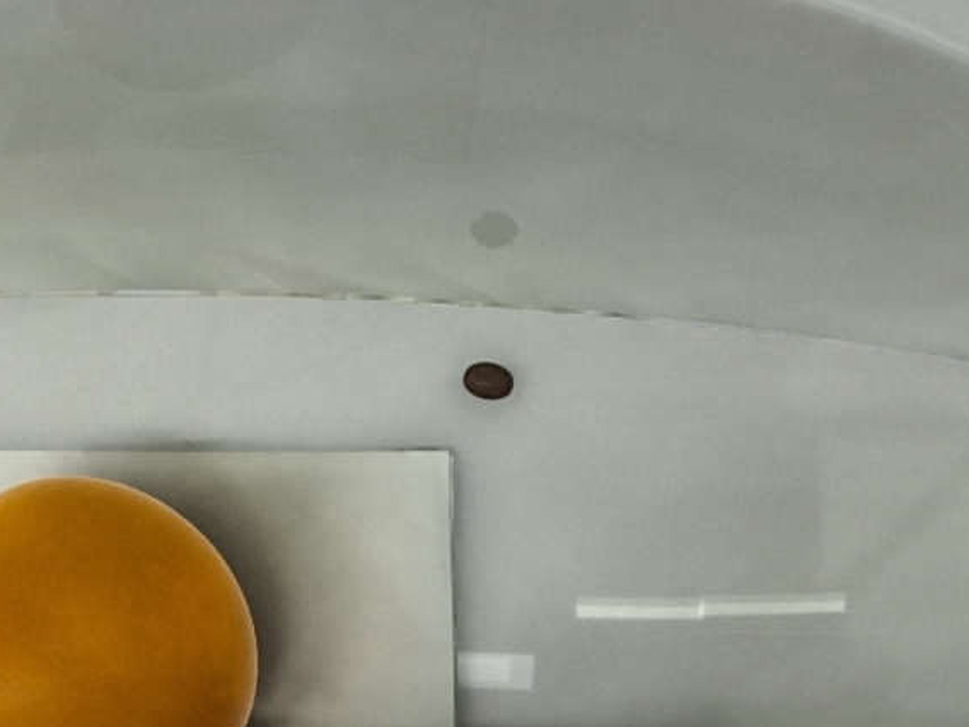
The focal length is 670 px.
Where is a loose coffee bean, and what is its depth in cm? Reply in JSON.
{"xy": [481, 374], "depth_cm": 13.4}
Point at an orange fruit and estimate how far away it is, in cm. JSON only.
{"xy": [110, 685], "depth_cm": 8.3}
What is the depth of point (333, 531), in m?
0.135
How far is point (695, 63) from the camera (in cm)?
5.3
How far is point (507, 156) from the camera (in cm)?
7.6
